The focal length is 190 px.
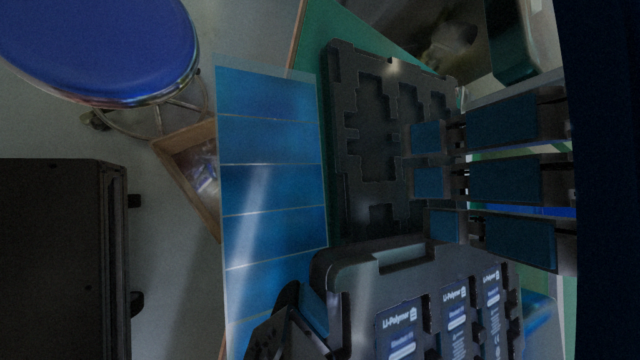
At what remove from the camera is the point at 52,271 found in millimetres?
359

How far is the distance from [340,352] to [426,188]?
0.116 metres

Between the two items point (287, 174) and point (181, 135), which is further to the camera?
point (181, 135)

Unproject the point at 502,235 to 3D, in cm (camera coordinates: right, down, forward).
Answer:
(10.8, 3.3, 11.3)

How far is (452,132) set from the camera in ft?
0.439

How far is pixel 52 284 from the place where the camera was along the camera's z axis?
0.358 metres

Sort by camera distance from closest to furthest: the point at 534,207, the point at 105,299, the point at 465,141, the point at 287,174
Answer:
the point at 465,141 < the point at 287,174 < the point at 534,207 < the point at 105,299

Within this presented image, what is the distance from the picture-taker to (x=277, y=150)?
18.5cm

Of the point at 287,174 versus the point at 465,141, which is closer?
the point at 465,141

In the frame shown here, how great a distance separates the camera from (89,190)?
388mm

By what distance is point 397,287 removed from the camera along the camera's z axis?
12.2 centimetres

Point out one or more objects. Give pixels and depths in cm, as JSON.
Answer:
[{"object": "blue film", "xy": [275, 226], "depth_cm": 17.9}, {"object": "clear backing sheet", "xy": [235, 64], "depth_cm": 17.5}]

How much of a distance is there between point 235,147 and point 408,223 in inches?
8.46

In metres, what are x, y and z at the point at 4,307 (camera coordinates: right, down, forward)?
(-0.548, 0.222, 0.333)

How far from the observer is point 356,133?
205mm

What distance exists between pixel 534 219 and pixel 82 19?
0.672 m

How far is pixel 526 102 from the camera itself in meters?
0.096

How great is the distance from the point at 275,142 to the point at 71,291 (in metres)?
0.533
